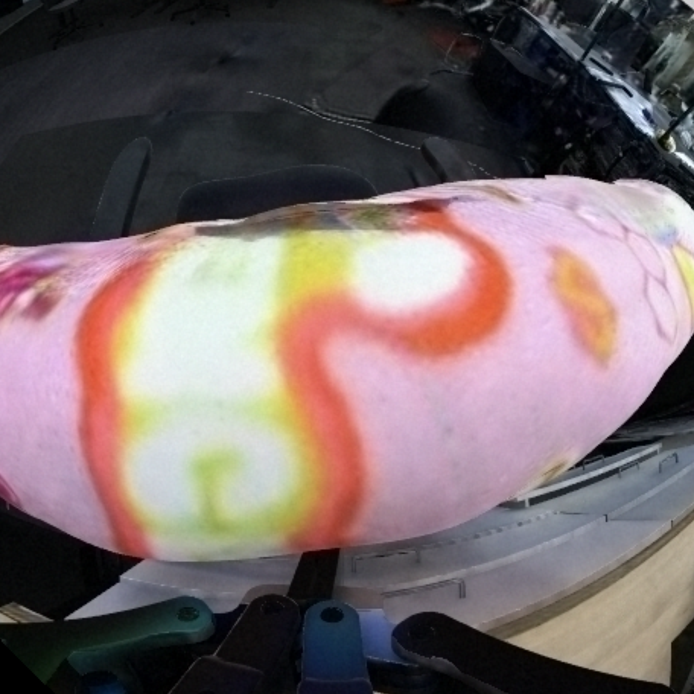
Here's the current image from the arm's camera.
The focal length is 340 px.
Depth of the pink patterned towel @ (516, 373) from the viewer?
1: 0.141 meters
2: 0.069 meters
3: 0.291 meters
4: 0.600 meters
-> 2
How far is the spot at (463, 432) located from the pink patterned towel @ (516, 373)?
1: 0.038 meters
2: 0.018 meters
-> 2
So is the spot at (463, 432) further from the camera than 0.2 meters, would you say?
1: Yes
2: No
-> 2
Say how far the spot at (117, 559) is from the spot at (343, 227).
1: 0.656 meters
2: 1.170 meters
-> 2
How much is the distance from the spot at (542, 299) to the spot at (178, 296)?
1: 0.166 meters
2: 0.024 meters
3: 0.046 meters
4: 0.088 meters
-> 4
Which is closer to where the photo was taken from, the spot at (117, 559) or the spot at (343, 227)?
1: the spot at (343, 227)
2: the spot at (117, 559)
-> 1
